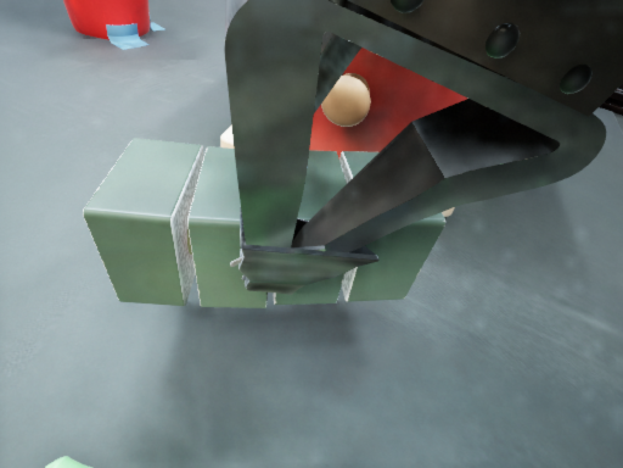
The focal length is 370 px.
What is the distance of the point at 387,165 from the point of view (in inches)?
2.75

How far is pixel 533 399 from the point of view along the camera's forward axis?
0.143m

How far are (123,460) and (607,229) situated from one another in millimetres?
285

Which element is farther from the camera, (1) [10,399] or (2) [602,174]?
(2) [602,174]

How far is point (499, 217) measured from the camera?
0.749 ft

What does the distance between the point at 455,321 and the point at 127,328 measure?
0.449 feet

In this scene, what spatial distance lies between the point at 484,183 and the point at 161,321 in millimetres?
128

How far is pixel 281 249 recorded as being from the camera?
74 mm

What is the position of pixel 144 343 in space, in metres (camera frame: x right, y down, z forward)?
(-0.062, 0.040, 0.137)

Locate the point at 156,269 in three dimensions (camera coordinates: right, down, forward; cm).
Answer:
(-4.4, 1.0, 10.4)

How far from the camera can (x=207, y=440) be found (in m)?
0.117

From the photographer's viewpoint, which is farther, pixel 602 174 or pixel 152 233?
pixel 602 174

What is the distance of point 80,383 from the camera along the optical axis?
0.124 metres

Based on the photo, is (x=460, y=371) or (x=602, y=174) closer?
(x=460, y=371)

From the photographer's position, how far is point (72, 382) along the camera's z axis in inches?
4.86

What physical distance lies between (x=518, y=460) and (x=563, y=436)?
0.023m

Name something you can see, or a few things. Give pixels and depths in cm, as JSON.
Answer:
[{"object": "blue tape", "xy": [119, 39], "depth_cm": 34.1}]

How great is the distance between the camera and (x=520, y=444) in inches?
5.12
